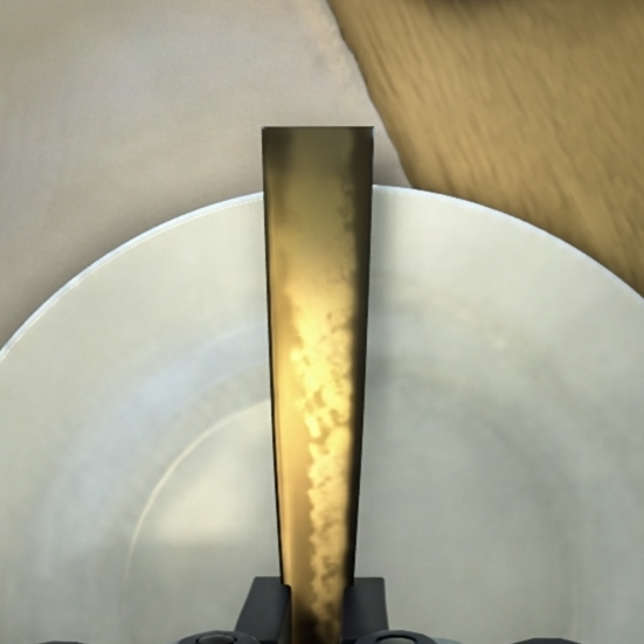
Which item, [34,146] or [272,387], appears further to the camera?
[34,146]

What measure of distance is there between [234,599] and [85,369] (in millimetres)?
58

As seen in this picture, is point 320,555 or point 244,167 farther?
point 244,167

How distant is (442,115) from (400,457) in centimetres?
7.5

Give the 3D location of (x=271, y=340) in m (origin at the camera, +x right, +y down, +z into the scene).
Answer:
(-0.009, 0.003, 0.170)

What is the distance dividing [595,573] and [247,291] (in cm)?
9.3

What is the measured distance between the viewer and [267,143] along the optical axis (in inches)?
6.80

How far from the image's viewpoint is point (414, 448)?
0.688 ft

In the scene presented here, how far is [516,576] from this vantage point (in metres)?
0.21

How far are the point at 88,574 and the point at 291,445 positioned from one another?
68 mm

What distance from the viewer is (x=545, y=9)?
0.712 feet

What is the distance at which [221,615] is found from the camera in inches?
8.27

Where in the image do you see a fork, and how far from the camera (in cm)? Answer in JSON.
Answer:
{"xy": [316, 371], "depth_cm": 16.9}

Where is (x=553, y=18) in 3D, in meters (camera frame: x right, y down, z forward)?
(0.050, -0.066, 0.217)

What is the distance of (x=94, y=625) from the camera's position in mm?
210

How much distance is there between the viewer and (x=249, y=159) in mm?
215

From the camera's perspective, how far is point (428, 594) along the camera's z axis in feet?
0.68

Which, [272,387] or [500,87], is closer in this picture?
[272,387]
